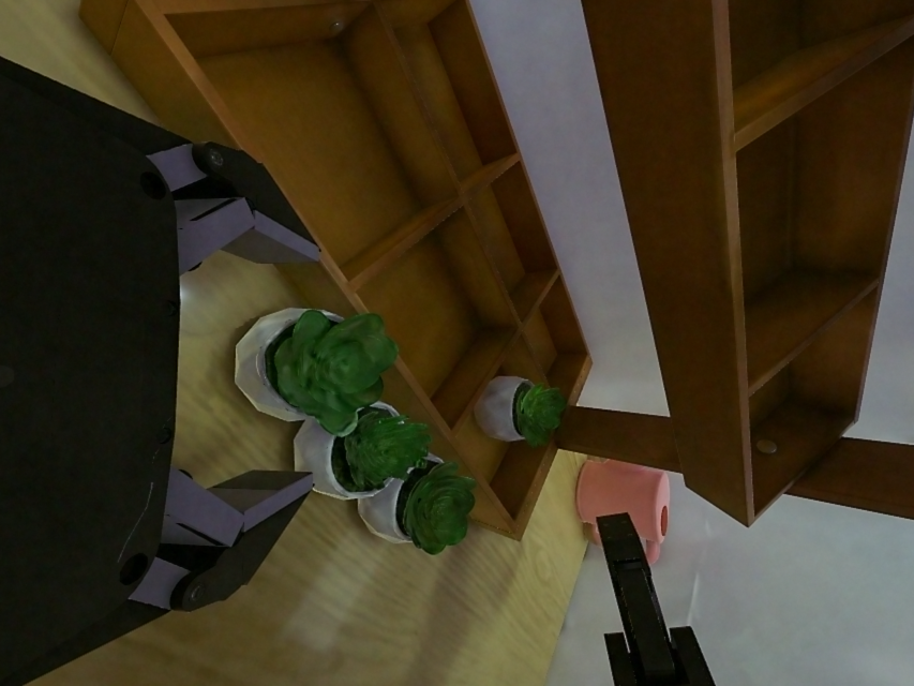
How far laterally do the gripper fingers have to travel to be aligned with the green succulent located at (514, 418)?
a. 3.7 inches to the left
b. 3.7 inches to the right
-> b.
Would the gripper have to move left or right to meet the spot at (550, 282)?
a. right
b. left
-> a.
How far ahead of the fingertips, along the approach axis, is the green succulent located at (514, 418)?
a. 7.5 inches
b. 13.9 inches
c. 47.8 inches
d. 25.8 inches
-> a.
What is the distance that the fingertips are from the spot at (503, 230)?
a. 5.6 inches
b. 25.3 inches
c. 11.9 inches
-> c.
